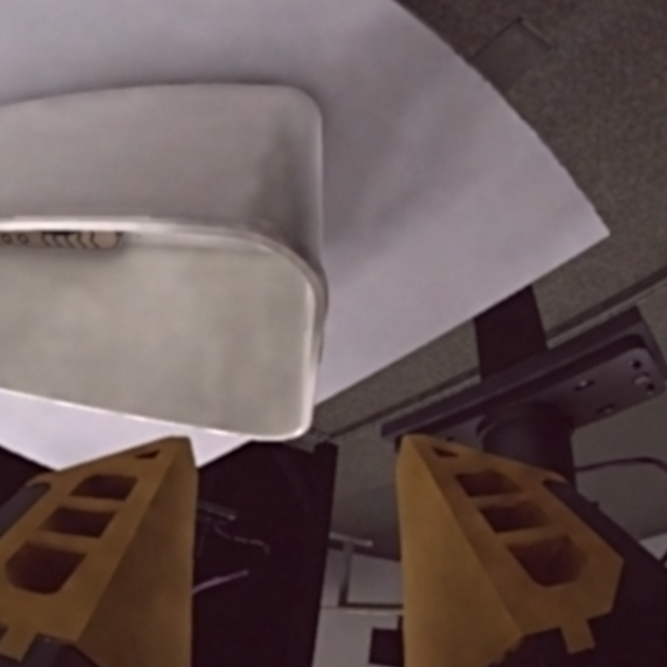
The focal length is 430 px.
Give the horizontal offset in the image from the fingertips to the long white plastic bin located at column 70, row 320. It's 10.1 centimetres left.
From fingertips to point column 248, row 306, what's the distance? Estimated at 9.6 centimetres.
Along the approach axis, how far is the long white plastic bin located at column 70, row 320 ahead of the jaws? About 8.6 centimetres.
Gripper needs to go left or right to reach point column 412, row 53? Right, I think.
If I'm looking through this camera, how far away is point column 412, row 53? Maybe 11.2 centimetres.
